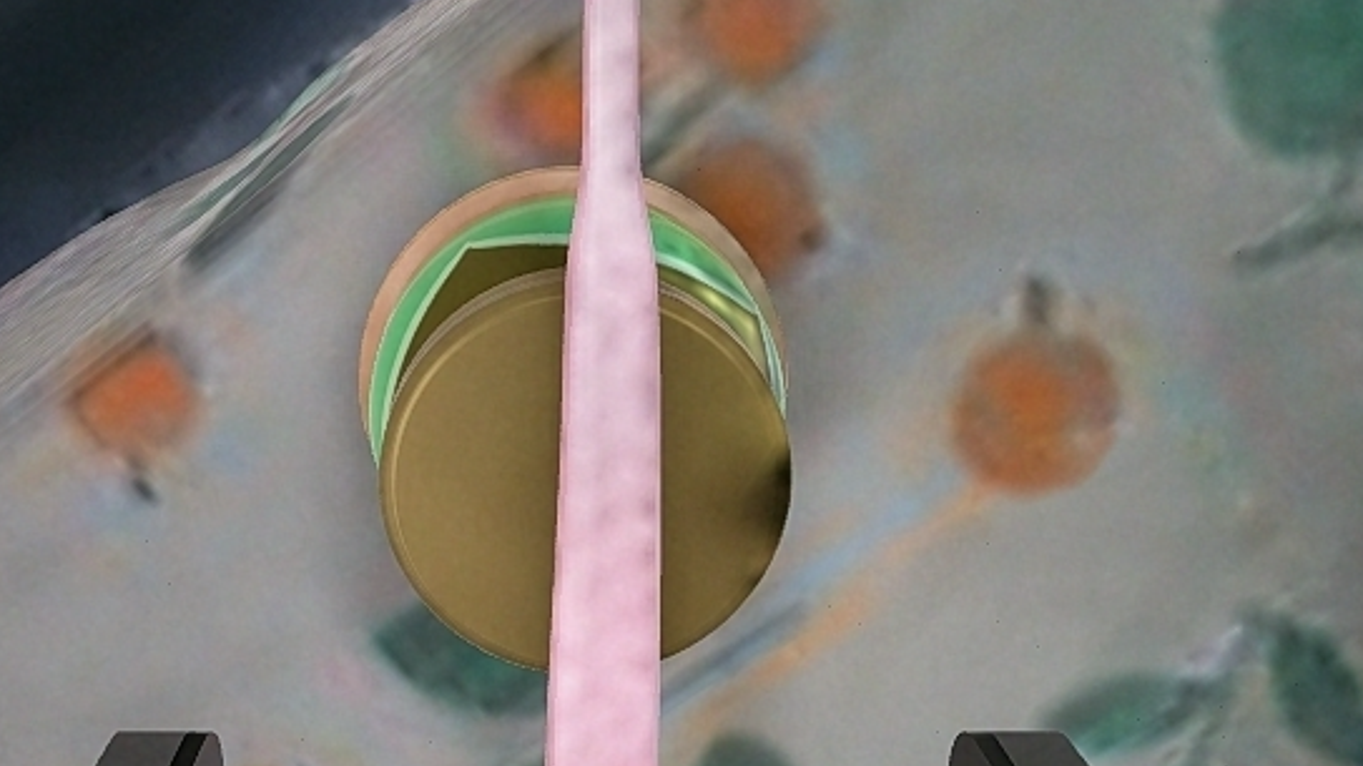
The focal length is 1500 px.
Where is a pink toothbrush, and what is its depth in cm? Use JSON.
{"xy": [583, 659], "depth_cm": 16.8}
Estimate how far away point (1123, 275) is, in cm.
21.7
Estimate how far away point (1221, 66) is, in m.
0.208
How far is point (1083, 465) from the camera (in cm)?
22.6
